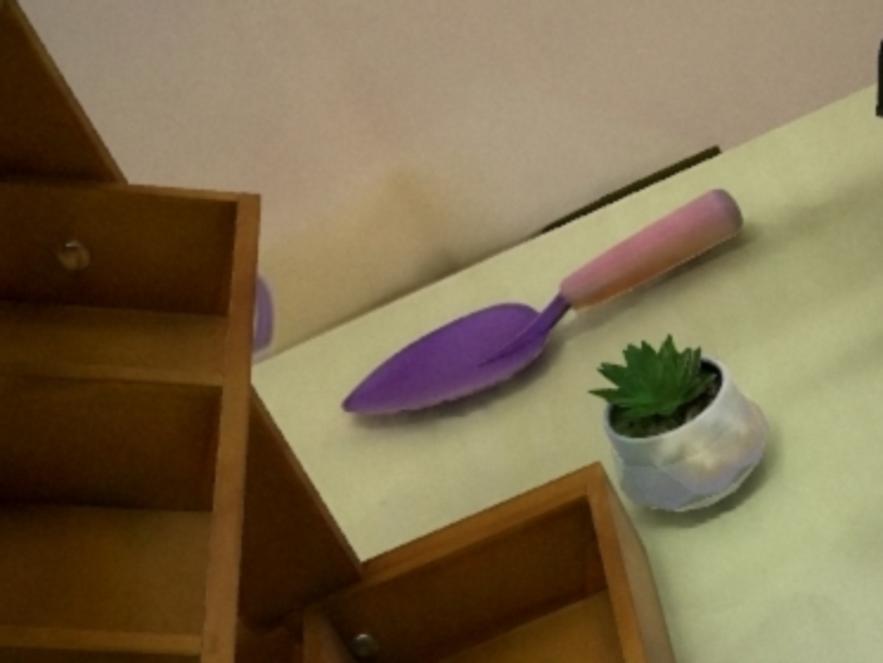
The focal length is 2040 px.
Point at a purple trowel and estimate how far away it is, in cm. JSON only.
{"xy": [694, 228], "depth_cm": 97.5}
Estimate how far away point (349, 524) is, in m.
0.934
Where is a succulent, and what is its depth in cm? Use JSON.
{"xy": [692, 458], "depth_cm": 80.6}
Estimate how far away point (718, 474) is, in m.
0.810
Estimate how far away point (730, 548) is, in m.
0.802
